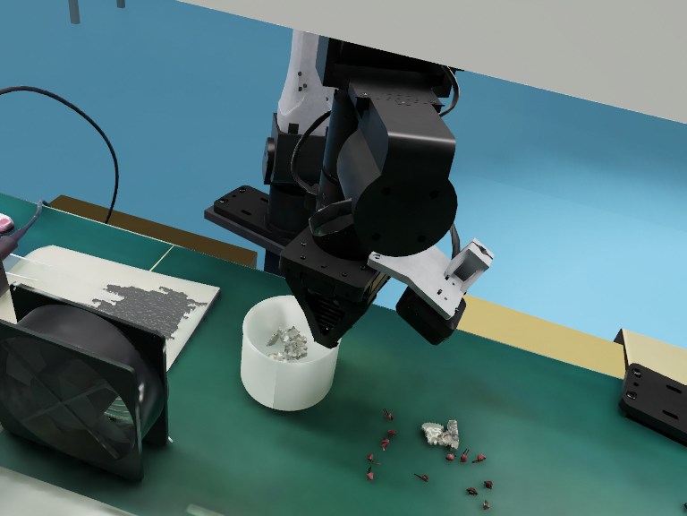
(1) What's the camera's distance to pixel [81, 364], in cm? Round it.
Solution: 42
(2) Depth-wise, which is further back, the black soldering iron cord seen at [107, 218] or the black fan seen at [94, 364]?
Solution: black soldering iron cord
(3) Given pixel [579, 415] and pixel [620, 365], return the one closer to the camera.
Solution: pixel [579, 415]
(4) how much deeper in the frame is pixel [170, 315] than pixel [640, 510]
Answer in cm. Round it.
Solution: 9
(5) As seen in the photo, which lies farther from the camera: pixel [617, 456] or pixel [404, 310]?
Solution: pixel [617, 456]
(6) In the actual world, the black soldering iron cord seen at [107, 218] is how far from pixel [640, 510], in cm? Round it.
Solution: 80
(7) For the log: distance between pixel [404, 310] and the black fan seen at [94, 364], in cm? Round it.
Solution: 21
